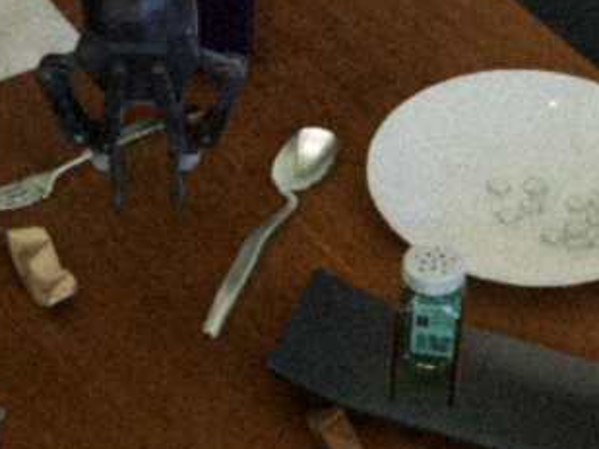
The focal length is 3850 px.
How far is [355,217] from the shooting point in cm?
259.0

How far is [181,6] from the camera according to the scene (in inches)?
96.46

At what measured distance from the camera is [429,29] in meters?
2.742

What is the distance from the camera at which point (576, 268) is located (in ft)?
8.301

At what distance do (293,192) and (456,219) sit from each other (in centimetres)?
11.5

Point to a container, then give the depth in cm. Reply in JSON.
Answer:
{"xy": [435, 335], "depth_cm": 240.1}

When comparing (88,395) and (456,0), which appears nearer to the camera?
(88,395)

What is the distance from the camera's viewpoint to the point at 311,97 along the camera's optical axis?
2683mm

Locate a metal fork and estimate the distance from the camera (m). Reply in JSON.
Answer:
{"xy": [43, 186], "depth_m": 2.601}

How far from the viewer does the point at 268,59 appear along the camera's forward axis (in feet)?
8.902

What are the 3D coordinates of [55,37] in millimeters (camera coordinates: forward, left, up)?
(2721, 173, 132)

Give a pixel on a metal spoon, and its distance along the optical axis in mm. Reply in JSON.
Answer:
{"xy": [299, 169], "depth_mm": 2622}

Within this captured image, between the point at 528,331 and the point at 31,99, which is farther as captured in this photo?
the point at 31,99

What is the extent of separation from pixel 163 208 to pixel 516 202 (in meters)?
0.238

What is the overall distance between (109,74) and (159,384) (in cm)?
20.2

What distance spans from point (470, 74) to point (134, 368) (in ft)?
1.142

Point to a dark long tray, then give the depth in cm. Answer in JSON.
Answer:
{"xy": [574, 432], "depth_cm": 242.9}

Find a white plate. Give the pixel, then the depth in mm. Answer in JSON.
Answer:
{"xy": [439, 194], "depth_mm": 2593}

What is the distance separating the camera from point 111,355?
2.485 metres

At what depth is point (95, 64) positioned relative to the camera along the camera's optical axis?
2.483m

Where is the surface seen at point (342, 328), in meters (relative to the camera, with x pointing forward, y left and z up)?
(2.480, -0.027, -0.067)

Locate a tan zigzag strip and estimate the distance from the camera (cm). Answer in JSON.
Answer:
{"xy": [43, 264], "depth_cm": 252.1}
